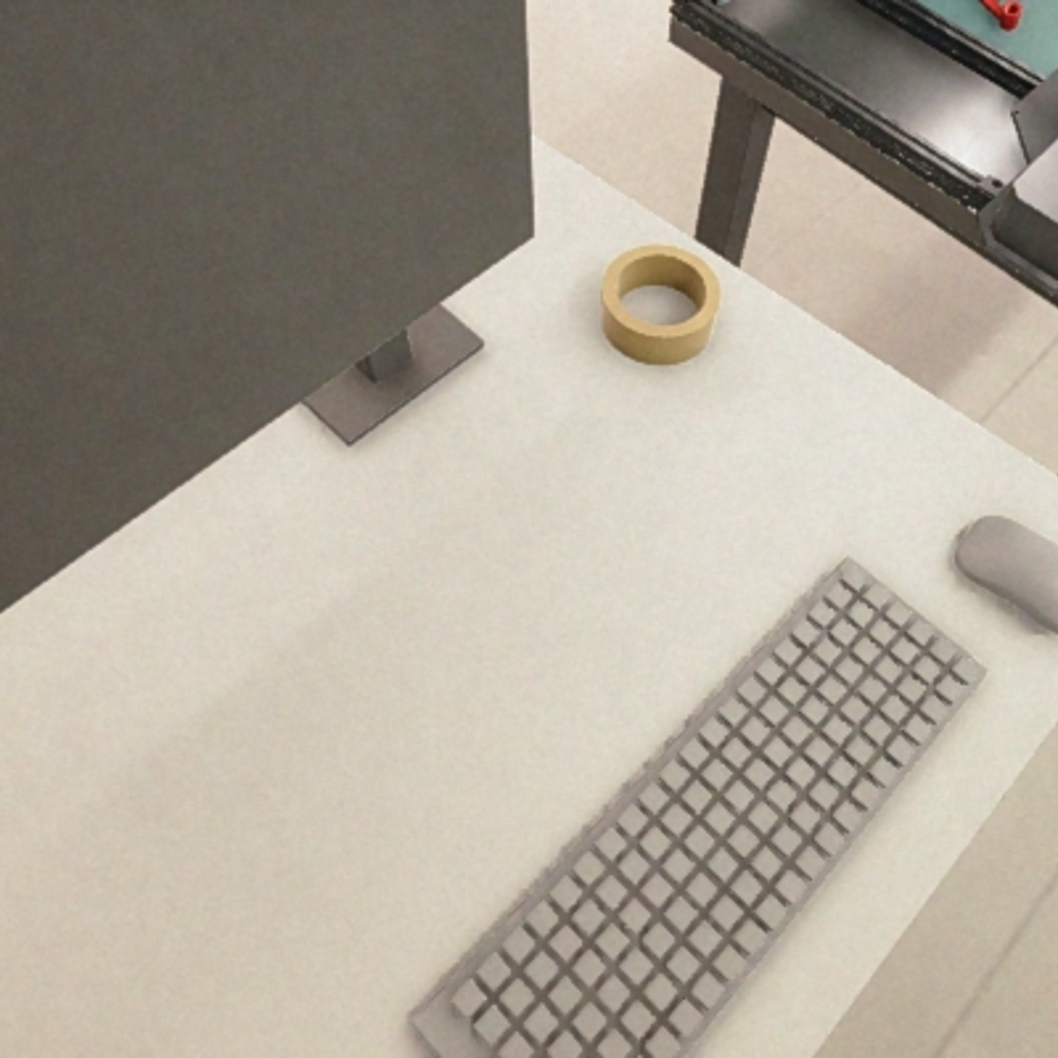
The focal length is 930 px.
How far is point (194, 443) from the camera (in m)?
0.56
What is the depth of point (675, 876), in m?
0.55
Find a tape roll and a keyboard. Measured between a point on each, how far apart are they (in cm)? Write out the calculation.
Tape roll: at (678, 263), depth ≈ 75.0 cm
Keyboard: at (689, 905), depth ≈ 54.5 cm
Difference across the image ≈ 43.6 cm
Depth difference = 75.0 − 54.5 = 20.5 cm
Total distance = √(difference across the image² + depth difference²) = √(43.6² + 20.5²) = 48.2 cm
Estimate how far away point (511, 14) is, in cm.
52.3
